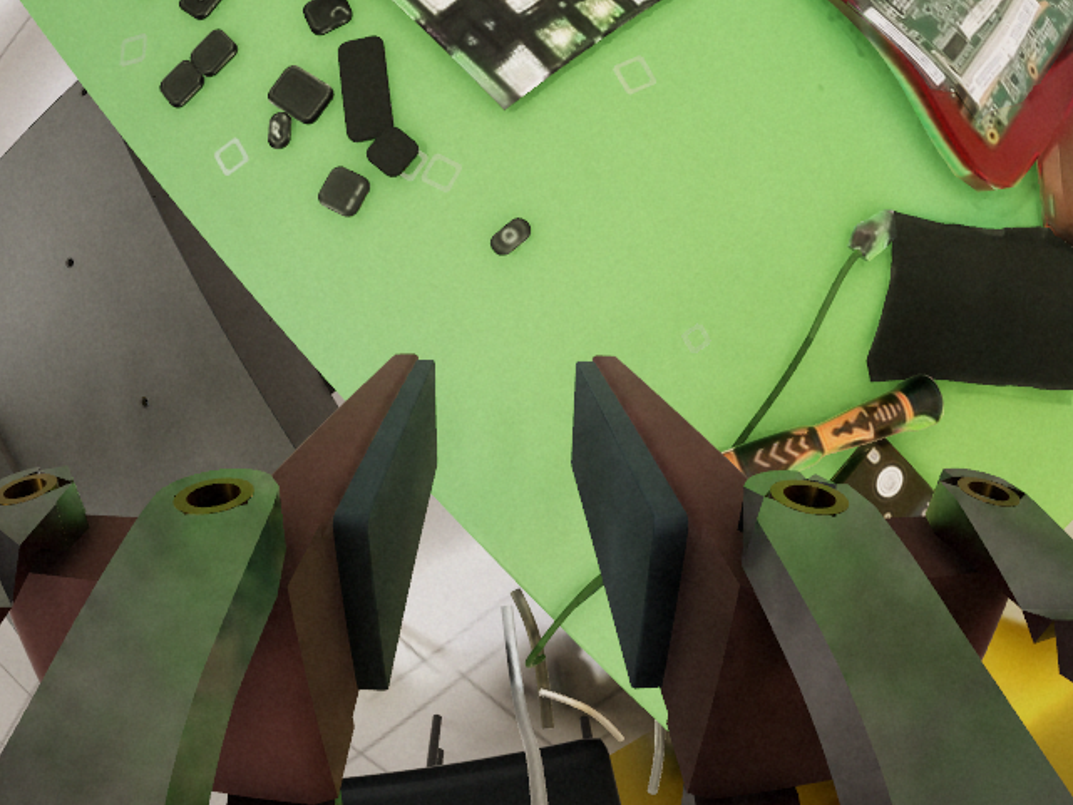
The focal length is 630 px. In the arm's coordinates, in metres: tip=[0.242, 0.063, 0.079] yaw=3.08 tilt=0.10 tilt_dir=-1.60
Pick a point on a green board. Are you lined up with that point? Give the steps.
Green board: at (1000, 20)
Spot straight below the gripper: (503, 346)
Error right in the image ≈ 0.196 m
Error up in the image ≈ 0.152 m
Image right, in the arm's axes = (cos(yaw), sin(yaw)) = (cos(3.08), sin(3.08)) = (-0.998, 0.062)
Image up, in the arm's axes = (-sin(yaw), cos(yaw)) = (-0.062, -0.998)
Move = error right × image right + error up × image up = 0.196 × (-0.998, 0.062) + 0.152 × (-0.062, -0.998) = (-0.205, -0.140) m
Target = tip + move = (0.242, 0.063) + (-0.205, -0.140) = (0.037, -0.077) m
Distance to move = √((-0.205)² + (-0.140)²) = 0.248 m
Lined up (within 0.02 m)? 0.248 ≥ 0.02, so no
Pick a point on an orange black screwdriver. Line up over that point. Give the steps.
Orange black screwdriver: at (916, 407)
Spot straight below the gripper: (503, 346)
Error right in the image ≈ 0.158 m
Error up in the image ≈ -0.013 m
Image right, in the arm's axes = (cos(yaw), sin(yaw)) = (cos(3.08), sin(3.08)) = (-0.998, 0.062)
Image up, in the arm's axes = (-sin(yaw), cos(yaw)) = (-0.062, -0.998)
Move = error right × image right + error up × image up = 0.158 × (-0.998, 0.062) + (-0.013) × (-0.062, -0.998) = (-0.157, 0.023) m
Target = tip + move = (0.242, 0.063) + (-0.157, 0.023) = (0.085, 0.086) m
Distance to move = √((-0.157)² + 0.023²) = 0.159 m
Lined up already (within 0.02 m)? 0.159 ≥ 0.02, so no
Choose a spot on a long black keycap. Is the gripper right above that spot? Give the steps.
Long black keycap: at (370, 91)
Spot straight below the gripper: (503, 346)
Error right in the image ≈ -0.048 m
Error up in the image ≈ 0.091 m
Image right, in the arm's axes = (cos(yaw), sin(yaw)) = (cos(3.08), sin(3.08)) = (-0.998, 0.062)
Image up, in the arm's axes = (-sin(yaw), cos(yaw)) = (-0.062, -0.998)
Move = error right × image right + error up × image up = -0.048 × (-0.998, 0.062) + 0.091 × (-0.062, -0.998) = (0.042, -0.094) m
Target = tip + move = (0.242, 0.063) + (0.042, -0.094) = (0.284, -0.031) m
Distance to move = √(0.042² + (-0.094)²) = 0.103 m
Lined up (within 0.02 m)? 0.103 ≥ 0.02, so no
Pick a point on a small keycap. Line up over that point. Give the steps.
Small keycap: at (186, 79)
Spot straight below the gripper: (503, 346)
Error right in the image ≈ -0.120 m
Error up in the image ≈ 0.106 m
Image right, in the arm's axes = (cos(yaw), sin(yaw)) = (cos(3.08), sin(3.08)) = (-0.998, 0.062)
Image up, in the arm's axes = (-sin(yaw), cos(yaw)) = (-0.062, -0.998)
Move = error right × image right + error up × image up = -0.120 × (-0.998, 0.062) + 0.106 × (-0.062, -0.998) = (0.113, -0.113) m
Target = tip + move = (0.242, 0.063) + (0.113, -0.113) = (0.355, -0.050) m
Distance to move = √(0.113² + (-0.113)²) = 0.160 m
Lined up already (within 0.02 m)? 0.160 ≥ 0.02, so no
